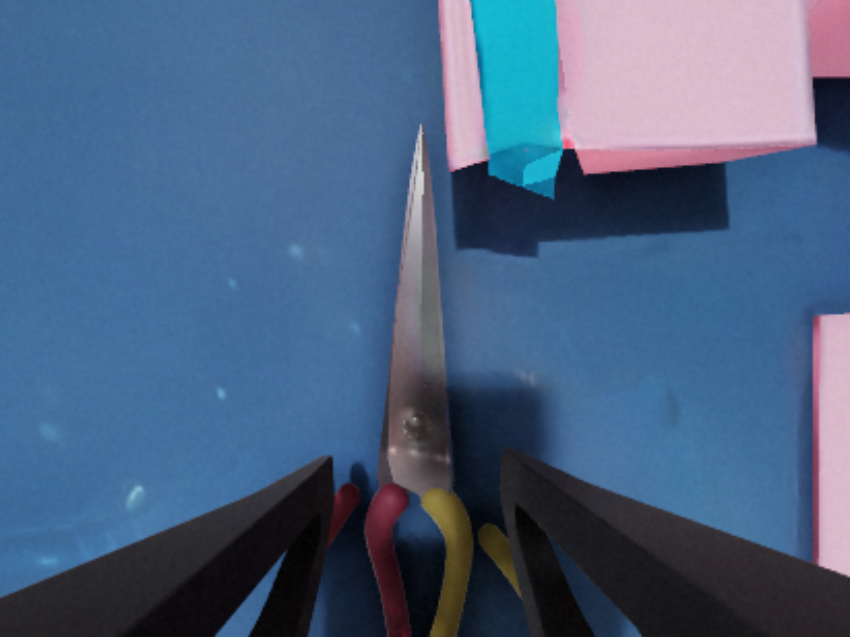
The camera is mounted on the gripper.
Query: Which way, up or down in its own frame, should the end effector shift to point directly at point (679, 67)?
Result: up
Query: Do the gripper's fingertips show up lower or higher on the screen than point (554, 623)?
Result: higher
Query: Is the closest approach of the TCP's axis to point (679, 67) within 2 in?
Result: no
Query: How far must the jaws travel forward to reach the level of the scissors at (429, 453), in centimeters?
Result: 1.6 cm
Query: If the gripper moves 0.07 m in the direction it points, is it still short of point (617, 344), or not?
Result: no
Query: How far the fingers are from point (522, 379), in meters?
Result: 0.048 m
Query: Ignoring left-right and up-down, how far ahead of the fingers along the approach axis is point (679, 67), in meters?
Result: 0.011 m
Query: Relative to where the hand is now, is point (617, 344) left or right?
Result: right
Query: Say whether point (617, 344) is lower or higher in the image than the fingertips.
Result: higher
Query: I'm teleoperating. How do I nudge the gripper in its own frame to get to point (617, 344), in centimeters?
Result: right by 6.6 cm / up by 2.7 cm / forward by 3.1 cm
